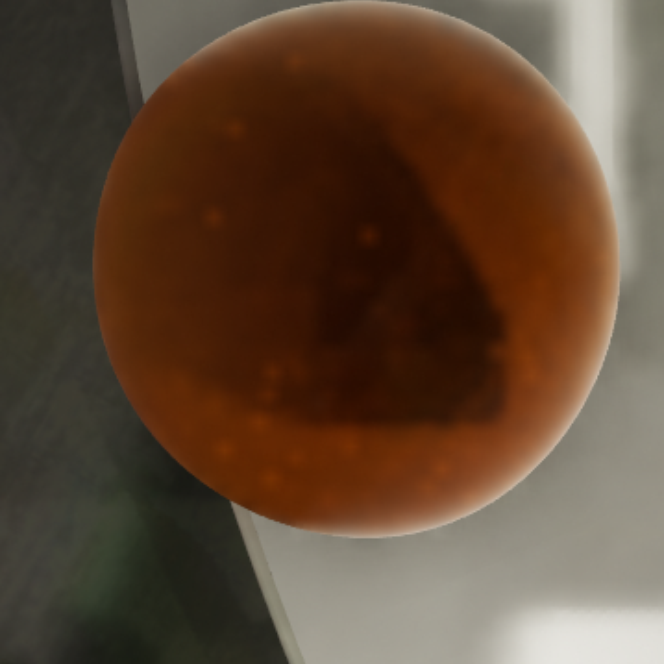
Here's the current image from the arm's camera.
In the real world, how wide is the orange ball located at [402, 256]? -> 6.5 centimetres
I want to know how far the orange ball located at [402, 256] is from the camera. -> 14.2 centimetres
